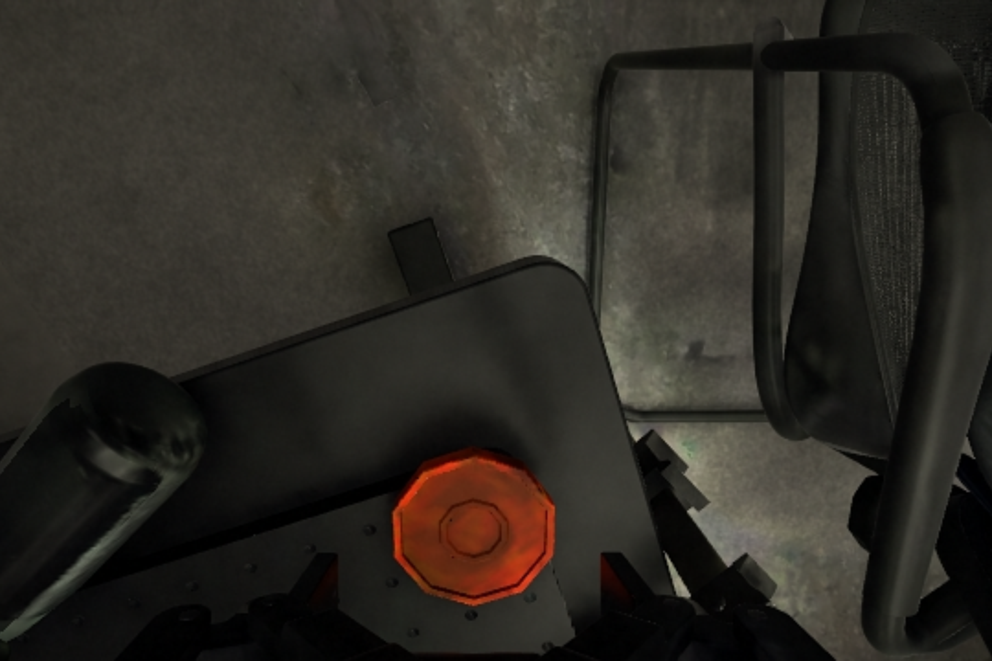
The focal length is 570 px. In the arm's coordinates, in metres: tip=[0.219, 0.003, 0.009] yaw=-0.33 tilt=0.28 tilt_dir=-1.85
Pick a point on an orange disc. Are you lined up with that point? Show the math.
Orange disc: pixel (506, 537)
Spot straight below the gripper: (467, 535)
Offset right in the picture ≈ 0.015 m
Offset up in the picture ≈ 0.000 m
Picture right, in the arm's axes = (cos(yaw), sin(yaw)) = (cos(-0.33), sin(-0.33)) = (0.946, -0.324)
Picture up, in the arm's axes = (-sin(yaw), cos(yaw)) = (0.324, 0.946)
Move = offset right · picture right + offset up · picture up = 0.015 · (0.946, -0.324) + 0.000 · (0.324, 0.946) = (0.014, -0.005) m
Goal = tip + move = (0.219, 0.003) + (0.014, -0.005) = (0.233, -0.002) m
Length of the move = √(0.014² + (-0.005)²) = 0.015 m
Lined up (within 0.02 m)? 0.015 < 0.02, so yes
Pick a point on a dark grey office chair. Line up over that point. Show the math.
Dark grey office chair: pixel (935, 384)
Spot straight below the gripper: (467, 535)
Offset right in the picture ≈ 0.248 m
Offset up in the picture ≈ 0.030 m
Picture right, in the arm's axes = (cos(yaw), sin(yaw)) = (cos(-0.33), sin(-0.33)) = (0.946, -0.324)
Picture up, in the arm's axes = (-sin(yaw), cos(yaw)) = (0.324, 0.946)
Move = offset right · picture right + offset up · picture up = 0.248 · (0.946, -0.324) + 0.030 · (0.324, 0.946) = (0.244, -0.052) m
Goal = tip + move = (0.219, 0.003) + (0.244, -0.052) = (0.463, -0.049) m
Length of the move = √(0.244² + (-0.052)²) = 0.249 m
Lined up before the move (within 0.02 m)? 0.249 ≥ 0.02, so no
